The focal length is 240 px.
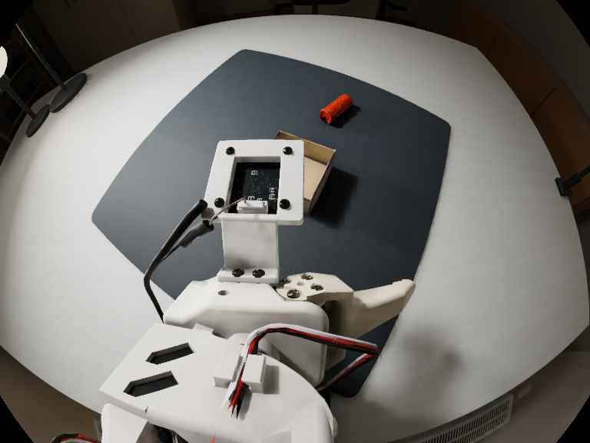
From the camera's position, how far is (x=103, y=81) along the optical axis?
1.216ft

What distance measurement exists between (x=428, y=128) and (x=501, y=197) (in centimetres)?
15.3

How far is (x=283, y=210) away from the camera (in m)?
0.094

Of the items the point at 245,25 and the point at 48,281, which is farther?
the point at 245,25

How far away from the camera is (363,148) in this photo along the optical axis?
0.891 ft

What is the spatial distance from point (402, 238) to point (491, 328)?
169 mm

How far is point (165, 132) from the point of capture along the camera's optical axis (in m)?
0.288

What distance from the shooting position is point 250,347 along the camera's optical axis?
0.061 m

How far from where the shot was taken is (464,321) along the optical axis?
201mm

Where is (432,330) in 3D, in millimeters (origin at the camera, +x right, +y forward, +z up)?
(144, 200, -114)

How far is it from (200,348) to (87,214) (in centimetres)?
33.4

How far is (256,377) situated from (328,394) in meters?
0.168

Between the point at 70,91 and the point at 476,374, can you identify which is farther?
the point at 70,91

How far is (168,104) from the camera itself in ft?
1.028

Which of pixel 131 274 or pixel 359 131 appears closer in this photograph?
pixel 131 274

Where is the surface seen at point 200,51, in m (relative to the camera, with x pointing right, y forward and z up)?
(-0.194, 0.371, 0.351)

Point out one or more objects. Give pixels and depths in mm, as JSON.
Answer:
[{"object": "red cylindrical battery", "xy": [329, 110], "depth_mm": 268}]

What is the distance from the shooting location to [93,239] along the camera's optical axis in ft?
0.775
